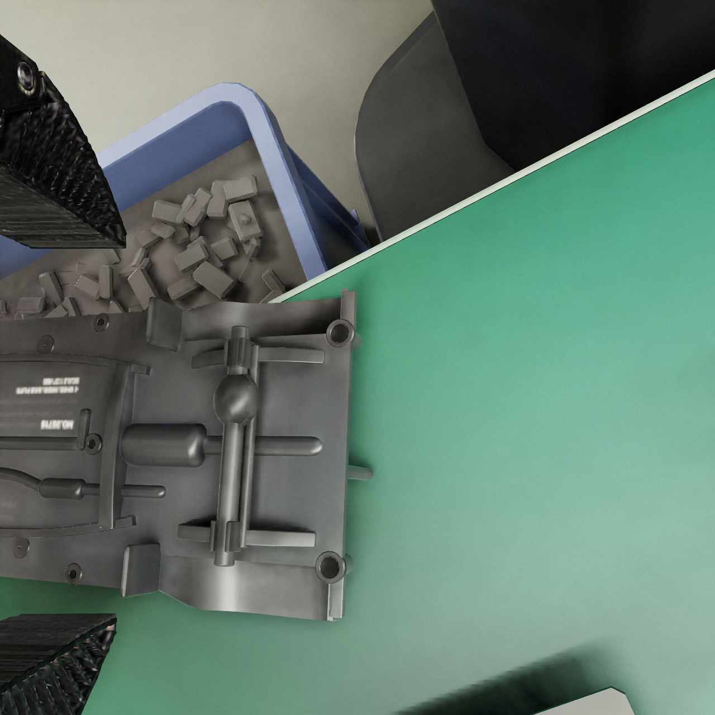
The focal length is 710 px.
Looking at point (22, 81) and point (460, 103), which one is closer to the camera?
point (22, 81)

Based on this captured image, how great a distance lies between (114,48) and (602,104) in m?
1.02

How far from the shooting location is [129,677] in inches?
7.69

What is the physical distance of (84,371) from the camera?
0.18 metres

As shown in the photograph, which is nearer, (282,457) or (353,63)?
(282,457)

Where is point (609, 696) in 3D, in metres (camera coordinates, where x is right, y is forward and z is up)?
(0.051, 0.144, -0.069)

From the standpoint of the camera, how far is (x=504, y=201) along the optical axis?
0.17 metres

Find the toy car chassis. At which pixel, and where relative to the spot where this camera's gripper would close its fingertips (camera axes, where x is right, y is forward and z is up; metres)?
[142, 457], offset (0.019, -0.024, -0.005)

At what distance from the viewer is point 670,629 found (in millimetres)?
155

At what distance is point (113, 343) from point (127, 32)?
1.13 meters

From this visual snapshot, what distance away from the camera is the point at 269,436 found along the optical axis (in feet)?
0.53

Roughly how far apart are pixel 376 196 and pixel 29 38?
0.86m

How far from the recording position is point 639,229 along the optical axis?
0.16m

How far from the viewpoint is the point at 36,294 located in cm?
79.0

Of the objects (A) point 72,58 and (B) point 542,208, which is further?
(A) point 72,58

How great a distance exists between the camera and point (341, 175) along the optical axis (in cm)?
99.8

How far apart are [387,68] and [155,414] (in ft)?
2.00

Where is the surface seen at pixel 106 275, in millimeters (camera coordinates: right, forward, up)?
(-258, 733, 84)
